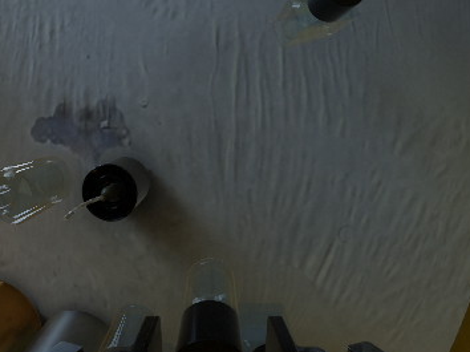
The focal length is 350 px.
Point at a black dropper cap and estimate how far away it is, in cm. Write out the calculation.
Location: (114, 193)
Opposite edges: (83, 180), (134, 208)
Size in the image = √((134 - 83)² + (208 - 180)²) = 58 px
Actual size ≈ 3.2 cm
Depth = focal length · actual size / size in the image = 350 · 3.2 / 58 = 19.3 cm
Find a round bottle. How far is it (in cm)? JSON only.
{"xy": [219, 286], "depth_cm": 19.0}
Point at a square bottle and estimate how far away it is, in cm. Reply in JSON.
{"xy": [296, 19], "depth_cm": 14.6}
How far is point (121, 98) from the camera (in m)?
0.203
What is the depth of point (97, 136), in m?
0.209
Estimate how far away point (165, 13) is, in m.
0.189
